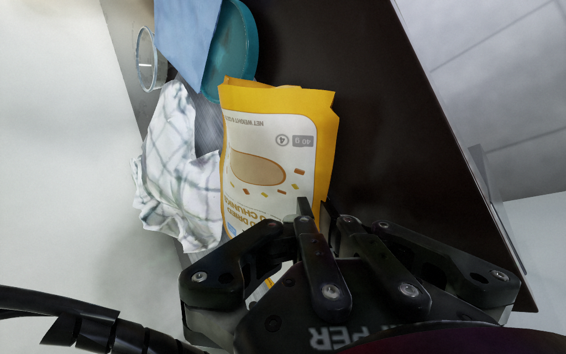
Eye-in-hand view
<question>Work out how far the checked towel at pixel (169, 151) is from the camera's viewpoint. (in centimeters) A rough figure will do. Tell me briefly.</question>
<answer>The checked towel at pixel (169, 151) sits about 28 centimetres away.</answer>
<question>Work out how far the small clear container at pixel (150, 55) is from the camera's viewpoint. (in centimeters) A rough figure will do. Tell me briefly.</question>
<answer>The small clear container at pixel (150, 55) sits about 38 centimetres away.</answer>
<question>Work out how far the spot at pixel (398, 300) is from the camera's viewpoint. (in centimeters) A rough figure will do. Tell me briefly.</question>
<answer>The spot at pixel (398, 300) sits about 7 centimetres away.</answer>
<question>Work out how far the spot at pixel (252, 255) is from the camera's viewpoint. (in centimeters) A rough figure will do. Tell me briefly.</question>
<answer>The spot at pixel (252, 255) sits about 10 centimetres away.</answer>
